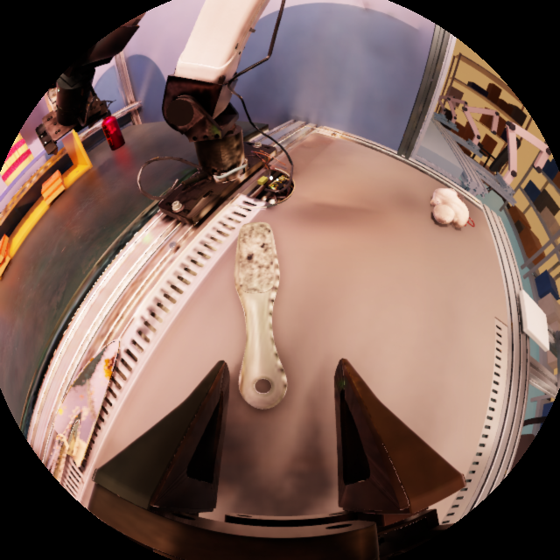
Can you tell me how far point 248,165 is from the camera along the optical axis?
10.09 inches

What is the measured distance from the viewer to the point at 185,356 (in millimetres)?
148

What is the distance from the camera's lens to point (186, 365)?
0.475ft

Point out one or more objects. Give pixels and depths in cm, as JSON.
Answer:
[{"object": "grey paddle-shaped brush", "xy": [249, 283], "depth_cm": 17.0}, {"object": "red spray bottle", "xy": [112, 129], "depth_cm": 32.8}, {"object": "yellow shelf", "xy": [75, 172], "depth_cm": 32.5}, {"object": "white plush toy", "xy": [442, 197], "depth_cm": 23.9}]

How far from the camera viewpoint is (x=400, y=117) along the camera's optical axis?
0.965 feet

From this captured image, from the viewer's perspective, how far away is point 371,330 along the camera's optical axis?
164mm

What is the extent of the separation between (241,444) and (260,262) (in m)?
0.151

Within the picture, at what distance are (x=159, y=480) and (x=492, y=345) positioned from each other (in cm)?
31.9

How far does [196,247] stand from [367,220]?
0.200 meters

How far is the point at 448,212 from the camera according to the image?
0.221 m

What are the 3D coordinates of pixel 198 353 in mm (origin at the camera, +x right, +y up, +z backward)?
(-66, -59, -150)

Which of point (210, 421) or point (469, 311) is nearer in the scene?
point (210, 421)

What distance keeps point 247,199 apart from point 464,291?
0.298 metres

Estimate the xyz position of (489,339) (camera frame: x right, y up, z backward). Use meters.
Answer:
(0.259, -0.073, -0.153)

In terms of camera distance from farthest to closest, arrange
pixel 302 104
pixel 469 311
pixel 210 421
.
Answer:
pixel 302 104 → pixel 469 311 → pixel 210 421

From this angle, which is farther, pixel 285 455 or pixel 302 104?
pixel 302 104

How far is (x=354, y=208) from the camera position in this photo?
0.785 feet

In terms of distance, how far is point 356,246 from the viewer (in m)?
0.208
